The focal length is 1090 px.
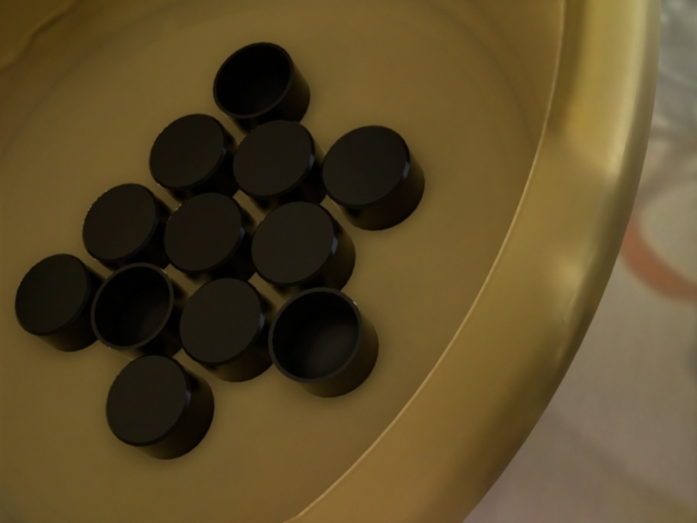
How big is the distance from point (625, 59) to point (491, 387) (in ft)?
0.258

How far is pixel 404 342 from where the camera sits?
1.290 ft

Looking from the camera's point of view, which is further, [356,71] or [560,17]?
[356,71]

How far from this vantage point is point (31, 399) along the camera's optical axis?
43.9cm

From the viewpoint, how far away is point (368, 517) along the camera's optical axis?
222mm

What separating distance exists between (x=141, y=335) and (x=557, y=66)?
0.238m

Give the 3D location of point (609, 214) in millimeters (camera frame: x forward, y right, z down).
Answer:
(232, 56, -10)

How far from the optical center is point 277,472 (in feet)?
1.279

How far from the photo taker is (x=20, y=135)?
49.6 cm

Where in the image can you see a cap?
(293, 263)

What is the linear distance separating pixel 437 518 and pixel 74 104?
0.332 metres

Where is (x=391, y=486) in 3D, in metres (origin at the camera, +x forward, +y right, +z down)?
(0.222, 0.009, 0.046)

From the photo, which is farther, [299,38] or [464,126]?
[299,38]

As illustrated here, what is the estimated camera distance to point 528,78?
0.403m

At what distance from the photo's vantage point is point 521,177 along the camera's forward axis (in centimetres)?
40.2

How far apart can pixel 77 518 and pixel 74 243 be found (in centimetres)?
11.8

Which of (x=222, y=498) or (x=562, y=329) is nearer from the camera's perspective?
(x=562, y=329)

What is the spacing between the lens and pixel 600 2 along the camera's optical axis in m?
0.246
